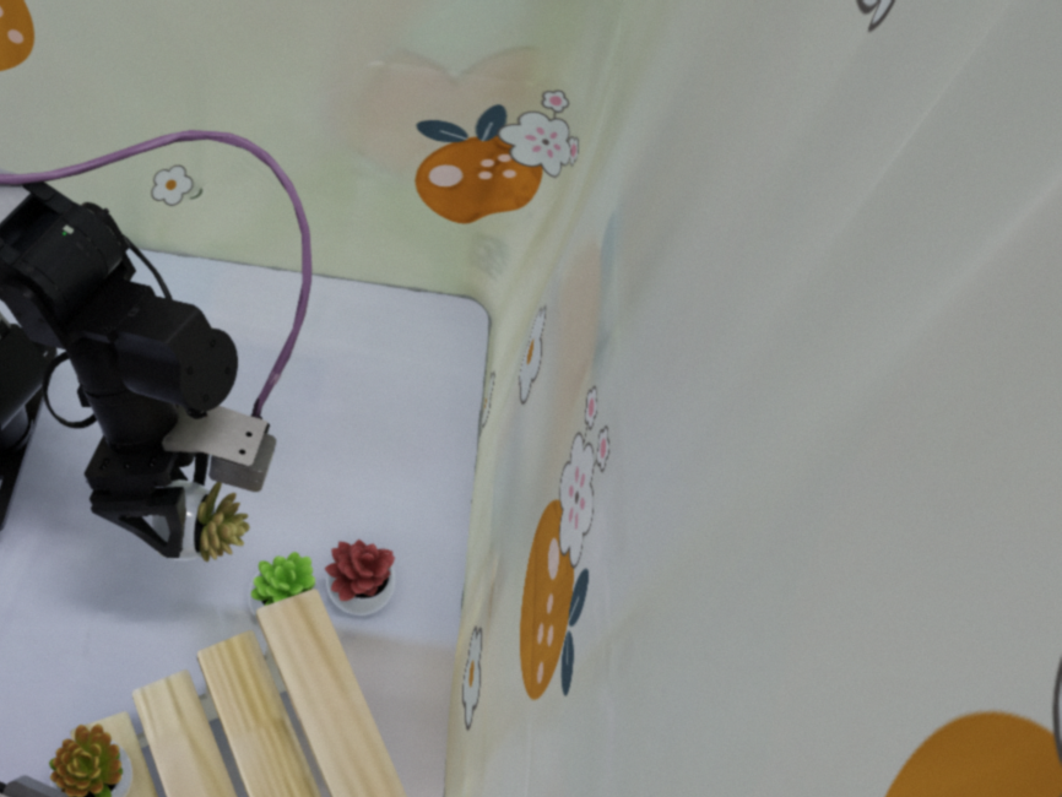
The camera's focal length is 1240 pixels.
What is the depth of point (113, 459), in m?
0.92
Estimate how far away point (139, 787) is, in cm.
102.8
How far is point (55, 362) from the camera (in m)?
0.91
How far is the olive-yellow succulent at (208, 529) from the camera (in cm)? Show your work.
Real size ≈ 5.8 cm
Endpoints: (208, 489), (209, 560)
Apparent size = √((209 − 208)² + (560 − 489)²) = 71 px
Distance from the camera = focal length × real size ÷ apparent size = 1240 × 5.8 ÷ 71 = 101.3 cm
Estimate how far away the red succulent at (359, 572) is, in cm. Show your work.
Real size ≈ 7.0 cm
Endpoints: (359, 539), (359, 615)
Apparent size = 615 − 539 = 76 px
Distance from the camera = focal length × real size ÷ apparent size = 1240 × 7.0 ÷ 76 = 114.2 cm
